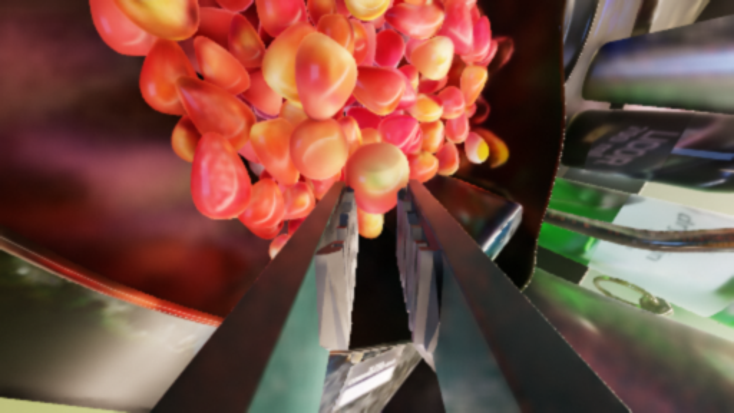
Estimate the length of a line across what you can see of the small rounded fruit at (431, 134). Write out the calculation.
True size ≈ 2.2 cm
Edge pixels: (430, 122), (434, 151)
Apparent size = √((434 - 430)² + (151 - 122)²) = 29 px
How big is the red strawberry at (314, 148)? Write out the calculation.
True size ≈ 2.4 cm
Edge pixels: (289, 148), (348, 148)
Apparent size = 348 - 289 = 59 px
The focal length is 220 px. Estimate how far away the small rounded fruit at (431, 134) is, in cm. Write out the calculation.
Depth = focal length × true size / apparent size = 220 × 2.2 / 29 = 16.7 cm
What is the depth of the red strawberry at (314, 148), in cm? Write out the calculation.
Depth = focal length × true size / apparent size = 220 × 2.4 / 59 = 8.9 cm
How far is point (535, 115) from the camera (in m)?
0.170
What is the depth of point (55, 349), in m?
0.088
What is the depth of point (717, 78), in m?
0.220
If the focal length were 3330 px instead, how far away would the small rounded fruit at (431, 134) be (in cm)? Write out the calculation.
Depth = focal length × true size / apparent size = 3330 × 2.2 / 29 = 252.6 cm
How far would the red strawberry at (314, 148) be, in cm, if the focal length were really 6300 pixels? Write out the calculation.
Depth = focal length × true size / apparent size = 6300 × 2.4 / 59 = 256.3 cm
